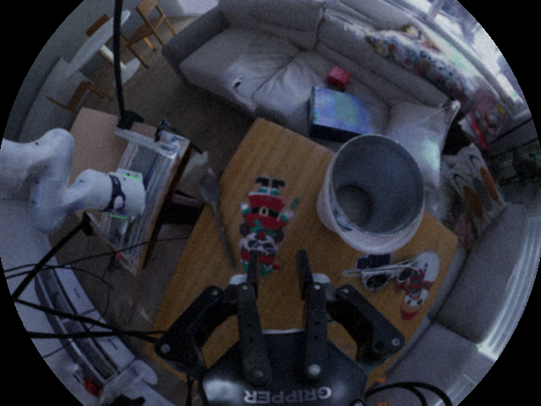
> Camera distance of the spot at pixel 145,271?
1280 mm
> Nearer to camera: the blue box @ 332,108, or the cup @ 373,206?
the cup
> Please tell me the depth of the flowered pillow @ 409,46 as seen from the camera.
572 mm
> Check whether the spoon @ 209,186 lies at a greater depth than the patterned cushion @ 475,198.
no
